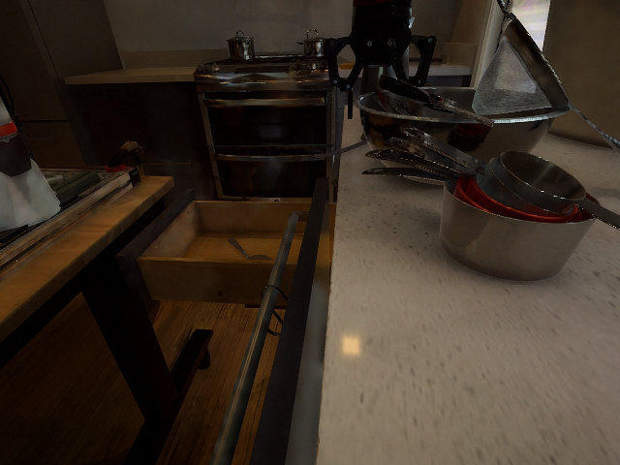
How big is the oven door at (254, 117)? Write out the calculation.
Physical size ≈ 74.0 cm
Opposite edges: (202, 119), (333, 116)
Apparent size = √((333 - 202)² + (119 - 116)²) = 131 px
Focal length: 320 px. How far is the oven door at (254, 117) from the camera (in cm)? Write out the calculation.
Depth = focal length · physical size / apparent size = 320 · 74.0 / 131 = 180.8 cm
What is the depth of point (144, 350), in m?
0.754
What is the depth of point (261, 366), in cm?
120.9
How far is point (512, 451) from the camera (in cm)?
12.1
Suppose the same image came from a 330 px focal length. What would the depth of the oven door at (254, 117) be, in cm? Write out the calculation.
Depth = focal length · physical size / apparent size = 330 · 74.0 / 131 = 186.4 cm
